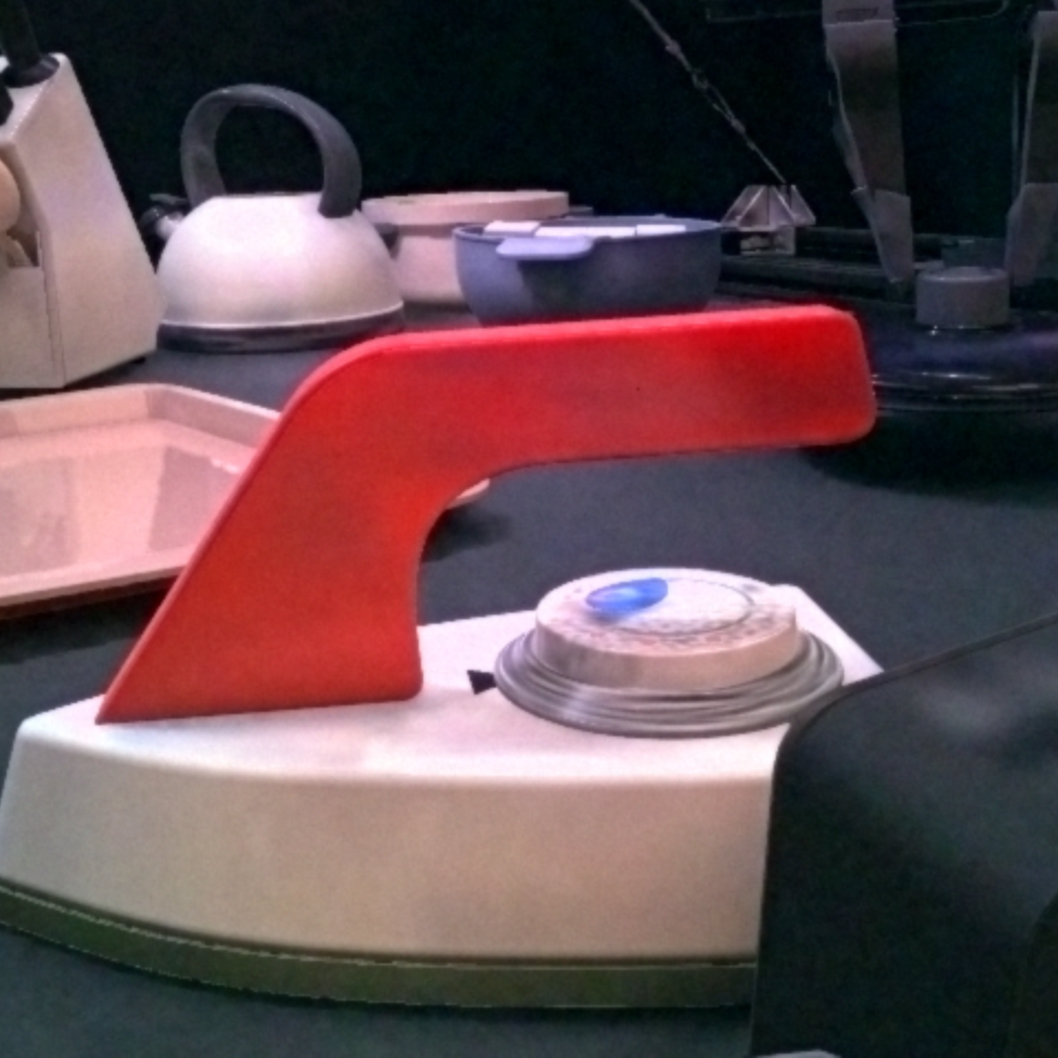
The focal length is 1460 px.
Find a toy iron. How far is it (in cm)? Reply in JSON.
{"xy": [499, 854], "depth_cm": 17.0}
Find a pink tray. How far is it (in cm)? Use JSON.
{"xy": [78, 534], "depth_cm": 37.3}
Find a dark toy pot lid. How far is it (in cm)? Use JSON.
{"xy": [1001, 362], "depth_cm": 38.0}
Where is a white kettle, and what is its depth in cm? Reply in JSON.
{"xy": [236, 267], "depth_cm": 67.0}
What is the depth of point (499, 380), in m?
0.185
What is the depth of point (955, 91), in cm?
92.6
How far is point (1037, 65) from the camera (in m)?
0.397
